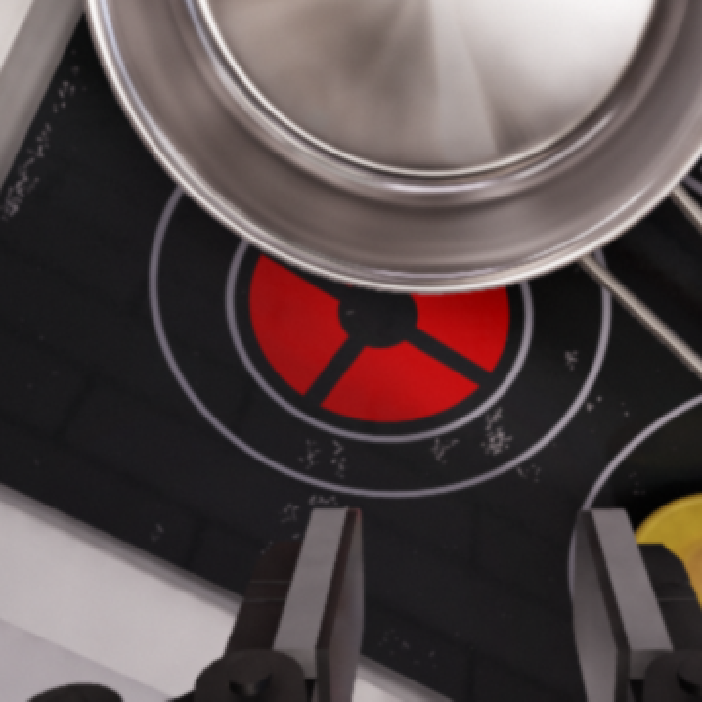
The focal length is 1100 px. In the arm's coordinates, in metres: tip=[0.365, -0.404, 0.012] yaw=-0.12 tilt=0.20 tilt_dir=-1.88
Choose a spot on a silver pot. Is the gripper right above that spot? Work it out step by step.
Silver pot: at (609, 63)
Spot straight below the gripper: (478, 337)
Offset right in the image ≈ 0.022 m
Offset up in the image ≈ 0.057 m
Image right, in the arm's axes = (cos(yaw), sin(yaw)) = (cos(-0.12), sin(-0.12)) = (0.993, -0.120)
Image up, in the arm's axes = (-sin(yaw), cos(yaw)) = (0.120, 0.993)
Move = offset right × image right + offset up × image up = 0.022 × (0.993, -0.120) + 0.057 × (0.120, 0.993) = (0.029, 0.054) m
New position = tip + move = (0.365, -0.404) + (0.029, 0.054) = (0.394, -0.350) m
Length of the move = √(0.029² + 0.054²) = 0.061 m
Lined up (within 0.02 m)? 0.061 ≥ 0.02, so no
